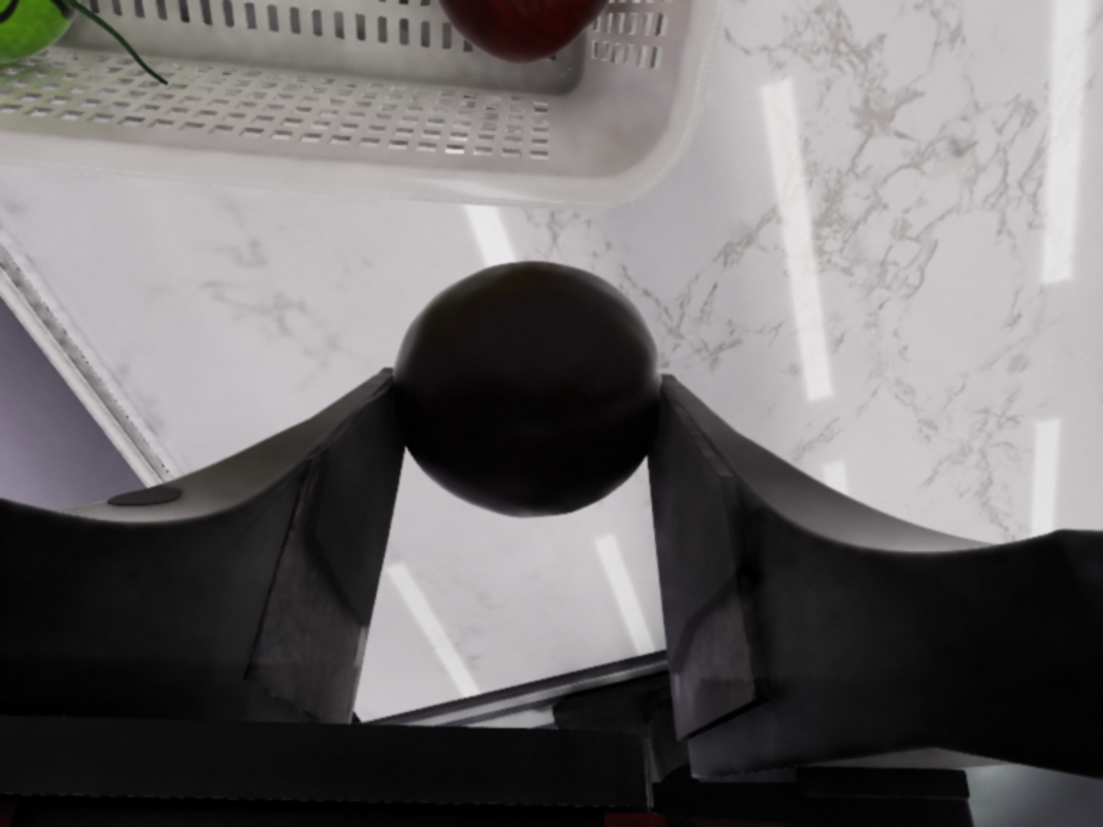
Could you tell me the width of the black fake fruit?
5.4cm

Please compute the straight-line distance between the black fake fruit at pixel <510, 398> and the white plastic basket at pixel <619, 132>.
17.3cm

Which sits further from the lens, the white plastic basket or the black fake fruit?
the white plastic basket

